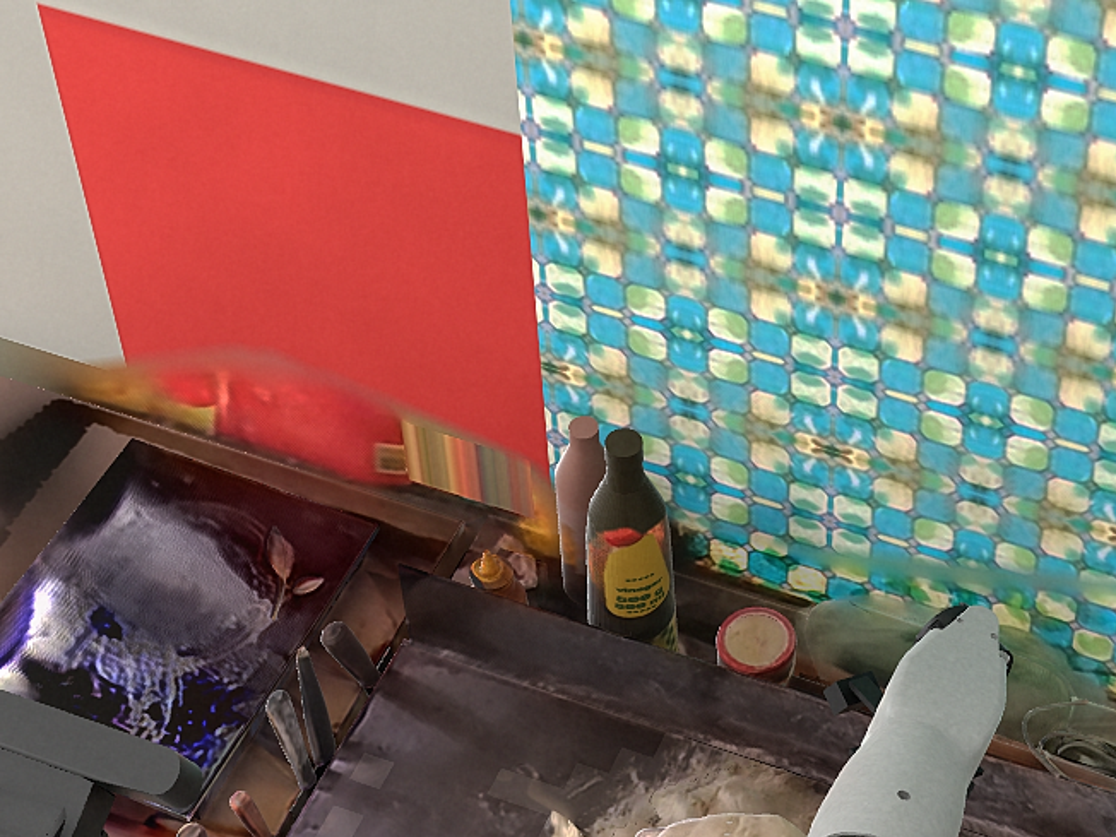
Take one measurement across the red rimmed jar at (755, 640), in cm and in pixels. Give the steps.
Actual size ≈ 7.4 cm
Edges: (719, 629), (795, 653)
Apparent size = √((795 - 719)² + (653 - 629)²) = 80 px
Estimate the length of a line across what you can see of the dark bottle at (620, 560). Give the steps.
Actual size ≈ 7.8 cm
Edges: (587, 563), (672, 557)
Apparent size = √((672 - 587)² + (563 - 557)²) = 85 px
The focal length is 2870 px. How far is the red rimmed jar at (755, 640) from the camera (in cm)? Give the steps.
Distance = focal length · actual size / apparent size = 2870 · 7.4 / 80 = 265.5 cm
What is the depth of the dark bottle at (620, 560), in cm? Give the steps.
Distance = focal length · actual size / apparent size = 2870 · 7.8 / 85 = 263.4 cm
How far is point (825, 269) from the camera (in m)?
2.429
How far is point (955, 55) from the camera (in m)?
2.196
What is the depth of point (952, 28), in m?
2.177
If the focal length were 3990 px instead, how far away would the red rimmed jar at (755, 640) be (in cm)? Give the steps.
Distance = focal length · actual size / apparent size = 3990 · 7.4 / 80 = 369.1 cm
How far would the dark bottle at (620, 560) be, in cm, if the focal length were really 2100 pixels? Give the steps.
Distance = focal length · actual size / apparent size = 2100 · 7.8 / 85 = 192.7 cm
